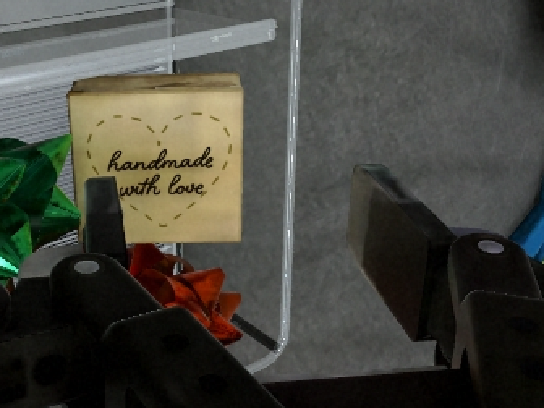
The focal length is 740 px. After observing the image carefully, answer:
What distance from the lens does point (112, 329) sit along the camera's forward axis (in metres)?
0.10

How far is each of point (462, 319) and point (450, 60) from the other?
27.4 centimetres

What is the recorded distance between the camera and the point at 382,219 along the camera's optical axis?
0.16 meters

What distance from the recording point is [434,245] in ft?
0.46

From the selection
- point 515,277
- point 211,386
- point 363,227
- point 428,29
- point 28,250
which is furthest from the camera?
point 428,29

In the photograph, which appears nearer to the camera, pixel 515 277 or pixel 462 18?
pixel 515 277

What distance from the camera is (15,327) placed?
10.9 cm

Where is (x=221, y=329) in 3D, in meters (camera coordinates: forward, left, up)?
(0.230, 0.016, -0.038)

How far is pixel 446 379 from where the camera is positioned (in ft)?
0.34

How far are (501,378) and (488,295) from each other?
0.02 m

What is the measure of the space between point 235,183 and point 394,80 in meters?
0.14

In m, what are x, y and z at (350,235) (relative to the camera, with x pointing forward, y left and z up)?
(0.178, -0.018, -0.007)

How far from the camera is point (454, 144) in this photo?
15.56 inches

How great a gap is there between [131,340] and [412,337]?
0.07 metres

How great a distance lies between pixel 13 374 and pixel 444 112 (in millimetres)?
305

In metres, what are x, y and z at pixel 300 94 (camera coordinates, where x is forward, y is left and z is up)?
(0.304, -0.011, 0.044)

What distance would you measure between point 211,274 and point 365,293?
0.522 ft

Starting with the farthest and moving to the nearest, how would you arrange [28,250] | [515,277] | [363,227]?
[28,250] → [363,227] → [515,277]

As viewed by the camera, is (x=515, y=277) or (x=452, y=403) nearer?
(x=452, y=403)

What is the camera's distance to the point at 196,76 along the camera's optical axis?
8.85 inches

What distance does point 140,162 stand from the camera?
0.22 m

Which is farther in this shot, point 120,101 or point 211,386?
point 120,101

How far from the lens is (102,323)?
0.10 metres
